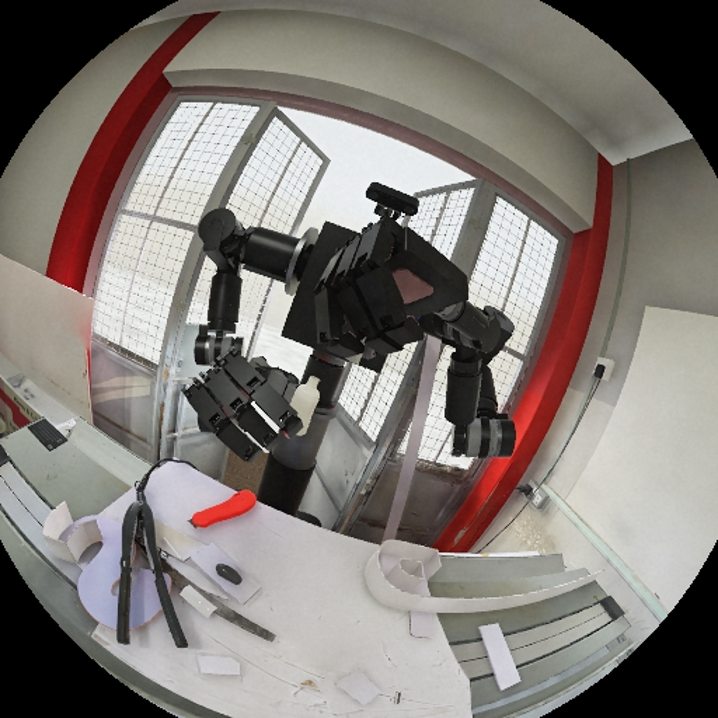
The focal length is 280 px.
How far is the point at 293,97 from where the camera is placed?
85.1cm

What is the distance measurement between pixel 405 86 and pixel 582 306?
1284 mm

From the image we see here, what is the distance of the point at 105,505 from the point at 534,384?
5.168 feet

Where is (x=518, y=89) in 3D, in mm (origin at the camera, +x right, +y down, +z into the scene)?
(821, -1393, 758)

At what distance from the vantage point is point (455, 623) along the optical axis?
31.8 centimetres

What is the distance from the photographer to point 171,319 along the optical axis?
1.02 meters

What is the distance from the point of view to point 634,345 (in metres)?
0.74

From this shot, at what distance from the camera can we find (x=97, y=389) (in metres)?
1.06

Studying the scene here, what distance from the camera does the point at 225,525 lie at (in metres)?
0.40

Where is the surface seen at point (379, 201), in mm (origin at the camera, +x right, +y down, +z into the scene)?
(58, -453, 705)

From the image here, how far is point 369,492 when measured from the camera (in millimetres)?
1270

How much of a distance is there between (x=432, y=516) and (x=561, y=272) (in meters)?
1.52

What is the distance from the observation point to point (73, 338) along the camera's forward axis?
73.0 centimetres

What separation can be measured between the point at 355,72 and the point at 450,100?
42.8cm

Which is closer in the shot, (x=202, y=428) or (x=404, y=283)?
(x=404, y=283)

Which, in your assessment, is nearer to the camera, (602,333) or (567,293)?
(602,333)

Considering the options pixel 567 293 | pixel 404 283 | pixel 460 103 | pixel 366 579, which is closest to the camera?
pixel 404 283
